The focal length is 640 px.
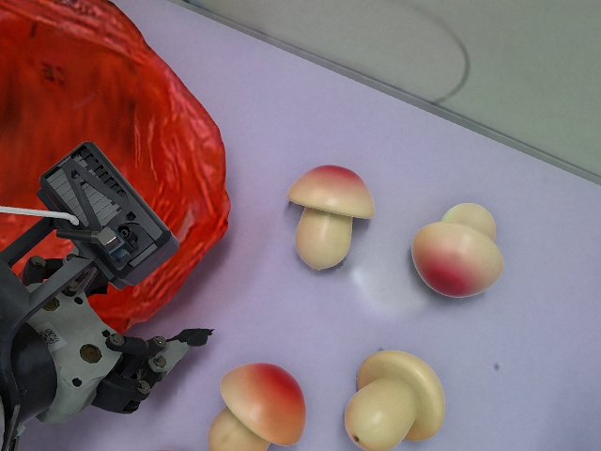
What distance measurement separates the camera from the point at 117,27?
0.499 meters

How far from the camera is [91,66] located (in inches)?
20.57

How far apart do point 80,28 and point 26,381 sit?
0.298 metres

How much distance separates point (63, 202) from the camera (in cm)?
30.4

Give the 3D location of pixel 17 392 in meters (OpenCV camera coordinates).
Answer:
(-0.137, 0.081, 0.309)

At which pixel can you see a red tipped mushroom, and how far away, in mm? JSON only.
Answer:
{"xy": [455, 240], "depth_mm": 443}

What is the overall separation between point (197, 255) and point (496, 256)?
0.678 feet

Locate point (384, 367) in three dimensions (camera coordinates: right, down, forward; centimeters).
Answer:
(5.7, 9.7, 43.7)

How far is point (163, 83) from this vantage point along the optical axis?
0.477 meters

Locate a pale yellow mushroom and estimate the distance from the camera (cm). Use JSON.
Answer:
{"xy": [403, 385], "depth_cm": 42.8}

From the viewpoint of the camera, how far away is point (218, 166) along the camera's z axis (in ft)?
1.469

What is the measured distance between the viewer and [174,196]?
454mm

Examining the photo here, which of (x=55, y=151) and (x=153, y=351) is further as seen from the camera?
(x=55, y=151)

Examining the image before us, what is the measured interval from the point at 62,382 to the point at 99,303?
5.39 inches

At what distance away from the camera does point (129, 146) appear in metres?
0.504

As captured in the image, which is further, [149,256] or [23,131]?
[23,131]

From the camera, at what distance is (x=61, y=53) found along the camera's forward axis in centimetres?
51.1

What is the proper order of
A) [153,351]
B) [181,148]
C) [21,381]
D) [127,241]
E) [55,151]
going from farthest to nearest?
[55,151]
[181,148]
[153,351]
[21,381]
[127,241]

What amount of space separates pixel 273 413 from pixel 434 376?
110 millimetres
